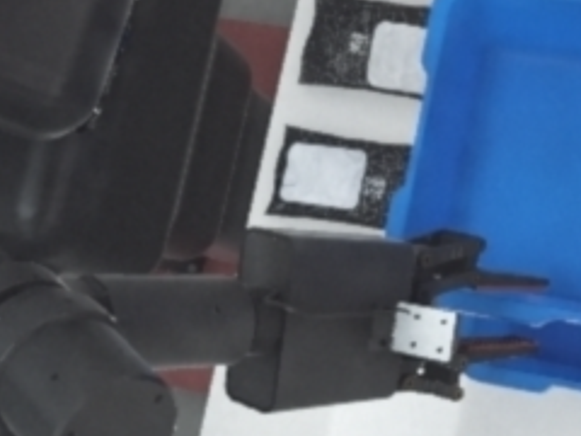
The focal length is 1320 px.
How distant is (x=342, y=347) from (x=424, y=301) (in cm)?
7.5

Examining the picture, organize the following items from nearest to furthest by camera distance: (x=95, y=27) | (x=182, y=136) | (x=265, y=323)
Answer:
1. (x=265, y=323)
2. (x=95, y=27)
3. (x=182, y=136)

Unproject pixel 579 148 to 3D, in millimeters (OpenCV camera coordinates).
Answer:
(204, -49, 919)

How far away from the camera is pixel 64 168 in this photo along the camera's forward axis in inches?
41.80

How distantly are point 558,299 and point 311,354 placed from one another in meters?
0.253

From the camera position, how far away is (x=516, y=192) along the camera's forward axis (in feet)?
3.041

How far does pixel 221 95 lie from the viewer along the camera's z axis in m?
1.338

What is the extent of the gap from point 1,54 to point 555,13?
38.1cm

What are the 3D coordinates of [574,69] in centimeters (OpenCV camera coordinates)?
(20.3, -10.7, 93.2)

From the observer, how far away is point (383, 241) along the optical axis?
0.738 metres

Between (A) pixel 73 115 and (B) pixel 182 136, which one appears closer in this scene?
(A) pixel 73 115

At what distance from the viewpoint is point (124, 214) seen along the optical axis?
113.7 cm

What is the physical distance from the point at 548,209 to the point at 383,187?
16.0cm

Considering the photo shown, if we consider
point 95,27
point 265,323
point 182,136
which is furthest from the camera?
point 182,136

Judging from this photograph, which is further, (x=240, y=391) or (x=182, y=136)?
(x=182, y=136)

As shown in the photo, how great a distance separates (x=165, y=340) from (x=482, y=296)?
10.82 inches

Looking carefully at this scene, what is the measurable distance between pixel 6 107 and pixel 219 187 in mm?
432

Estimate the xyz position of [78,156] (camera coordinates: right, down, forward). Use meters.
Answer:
(-0.165, -0.048, 1.067)

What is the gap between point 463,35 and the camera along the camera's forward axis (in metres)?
0.914

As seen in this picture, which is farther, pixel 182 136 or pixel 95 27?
pixel 182 136

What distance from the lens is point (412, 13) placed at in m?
1.051

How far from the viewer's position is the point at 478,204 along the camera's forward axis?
93.4cm

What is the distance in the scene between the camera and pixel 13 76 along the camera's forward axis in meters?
0.946
